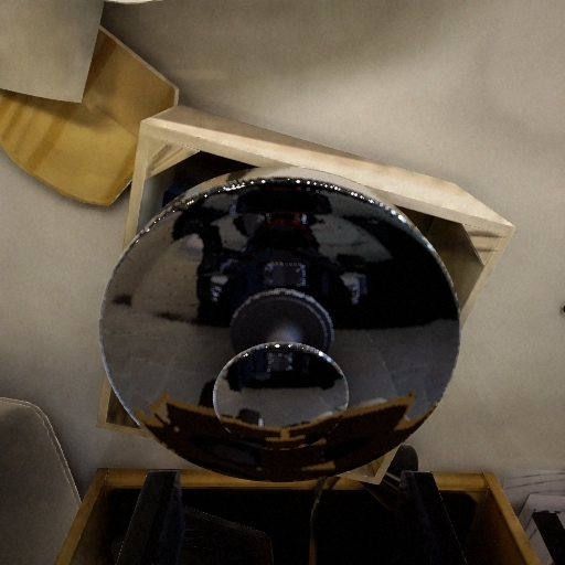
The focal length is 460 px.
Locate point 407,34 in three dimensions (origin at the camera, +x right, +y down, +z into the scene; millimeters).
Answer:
(51, -101, 187)

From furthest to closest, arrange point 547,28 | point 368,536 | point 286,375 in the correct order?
point 368,536, point 547,28, point 286,375

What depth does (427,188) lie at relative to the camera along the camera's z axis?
0.18m

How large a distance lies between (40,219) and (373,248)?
167 mm

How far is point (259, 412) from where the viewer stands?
0.456ft

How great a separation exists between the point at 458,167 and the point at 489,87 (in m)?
0.04

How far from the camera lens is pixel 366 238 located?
0.14m

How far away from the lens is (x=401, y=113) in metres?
0.20

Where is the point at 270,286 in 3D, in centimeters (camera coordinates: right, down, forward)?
(-0.4, 0.1, 14.6)

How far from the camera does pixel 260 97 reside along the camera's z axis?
197mm

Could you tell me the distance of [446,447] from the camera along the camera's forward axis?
0.937ft

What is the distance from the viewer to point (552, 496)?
0.30 metres

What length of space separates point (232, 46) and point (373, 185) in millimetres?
90

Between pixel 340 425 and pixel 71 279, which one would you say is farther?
pixel 71 279

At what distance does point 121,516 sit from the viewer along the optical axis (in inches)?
11.46

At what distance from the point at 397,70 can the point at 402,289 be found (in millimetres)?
102

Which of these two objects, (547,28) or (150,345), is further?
(547,28)
